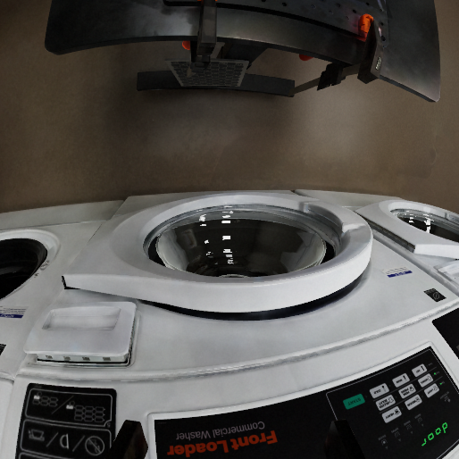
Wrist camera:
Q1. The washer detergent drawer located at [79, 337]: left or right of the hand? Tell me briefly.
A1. Should be left.

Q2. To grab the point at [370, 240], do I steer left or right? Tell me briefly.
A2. My answer: right.

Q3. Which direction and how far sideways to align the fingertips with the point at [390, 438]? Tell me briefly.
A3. Around 14.7 cm to the right.

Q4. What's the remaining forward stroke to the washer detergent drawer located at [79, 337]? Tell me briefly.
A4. 12.5 cm.

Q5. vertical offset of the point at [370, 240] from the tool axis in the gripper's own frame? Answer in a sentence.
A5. That's 5.6 cm up, gripper frame.

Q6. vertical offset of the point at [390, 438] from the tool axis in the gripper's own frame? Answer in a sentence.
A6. You need 10.2 cm down.

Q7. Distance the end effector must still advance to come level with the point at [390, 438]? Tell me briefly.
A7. 4.3 cm ahead.

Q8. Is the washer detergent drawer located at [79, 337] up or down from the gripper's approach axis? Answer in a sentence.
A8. The gripper should go down.

